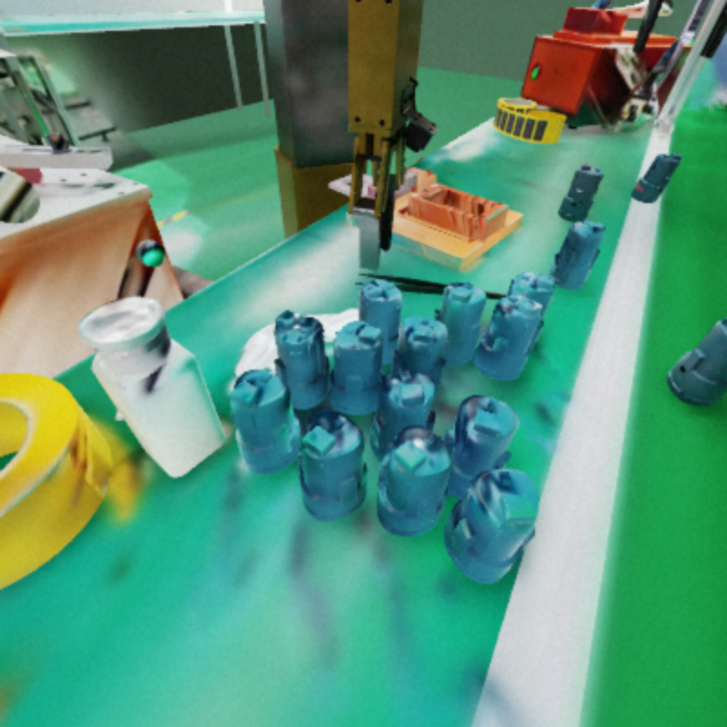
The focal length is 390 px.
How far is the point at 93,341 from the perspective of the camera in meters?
0.203

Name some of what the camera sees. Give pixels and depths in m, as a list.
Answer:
- blue cylinder [584,174]: 0.572 m

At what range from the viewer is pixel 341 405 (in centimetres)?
31.7

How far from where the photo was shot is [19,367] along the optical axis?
347mm

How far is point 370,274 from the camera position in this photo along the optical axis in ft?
1.556

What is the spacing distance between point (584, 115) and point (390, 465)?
3.843 feet

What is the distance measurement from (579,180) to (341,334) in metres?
0.517

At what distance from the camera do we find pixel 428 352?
0.289 meters

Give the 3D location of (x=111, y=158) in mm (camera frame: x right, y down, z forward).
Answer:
(-236, -192, 370)

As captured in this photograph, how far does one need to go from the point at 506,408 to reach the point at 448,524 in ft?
0.264

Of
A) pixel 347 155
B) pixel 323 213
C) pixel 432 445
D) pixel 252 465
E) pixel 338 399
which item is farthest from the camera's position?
pixel 323 213

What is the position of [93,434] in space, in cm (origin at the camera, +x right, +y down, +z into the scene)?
(-18.5, 4.9, 27.1)

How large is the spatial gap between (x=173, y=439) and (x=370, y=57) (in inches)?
12.84

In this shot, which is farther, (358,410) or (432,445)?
(358,410)

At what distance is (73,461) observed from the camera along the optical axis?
0.241 metres

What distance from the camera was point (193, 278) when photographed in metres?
0.518

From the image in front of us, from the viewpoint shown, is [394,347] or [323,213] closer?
[394,347]

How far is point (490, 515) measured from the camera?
0.641 feet
